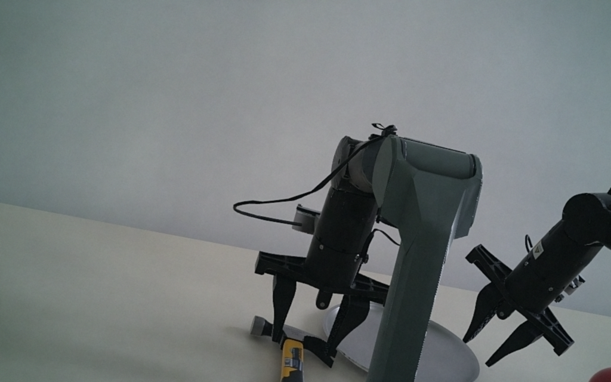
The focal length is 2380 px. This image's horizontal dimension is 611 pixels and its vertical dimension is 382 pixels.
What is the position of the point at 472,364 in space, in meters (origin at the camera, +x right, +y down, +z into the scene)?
(0.203, 0.211, 2.893)

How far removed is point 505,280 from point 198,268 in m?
0.397

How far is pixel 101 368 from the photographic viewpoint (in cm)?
261.9

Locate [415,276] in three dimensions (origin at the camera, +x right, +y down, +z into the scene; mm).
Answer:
(104, 81, 2252)

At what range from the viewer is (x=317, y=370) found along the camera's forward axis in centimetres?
277.6

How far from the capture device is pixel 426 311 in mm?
2258

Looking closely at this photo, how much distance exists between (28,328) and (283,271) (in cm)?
29.6

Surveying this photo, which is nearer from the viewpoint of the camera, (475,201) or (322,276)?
(475,201)

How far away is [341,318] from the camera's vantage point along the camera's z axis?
263.3cm

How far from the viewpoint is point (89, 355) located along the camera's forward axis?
103.86 inches

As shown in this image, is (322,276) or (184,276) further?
(184,276)

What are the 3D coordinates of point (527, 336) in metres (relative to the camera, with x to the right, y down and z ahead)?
(0.256, 0.169, 2.746)

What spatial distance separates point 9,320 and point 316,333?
40.4 cm

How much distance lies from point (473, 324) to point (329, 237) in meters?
0.296

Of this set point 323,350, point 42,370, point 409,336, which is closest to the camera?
point 409,336

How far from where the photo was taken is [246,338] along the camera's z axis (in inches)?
109.99

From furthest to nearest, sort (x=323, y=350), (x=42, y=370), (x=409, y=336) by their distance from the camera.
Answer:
(x=323, y=350)
(x=42, y=370)
(x=409, y=336)

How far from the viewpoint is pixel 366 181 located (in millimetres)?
2479

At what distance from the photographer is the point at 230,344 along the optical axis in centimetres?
276.7

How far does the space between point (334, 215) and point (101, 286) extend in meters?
0.365

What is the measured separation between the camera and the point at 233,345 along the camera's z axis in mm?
2767

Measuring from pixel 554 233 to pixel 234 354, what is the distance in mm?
394
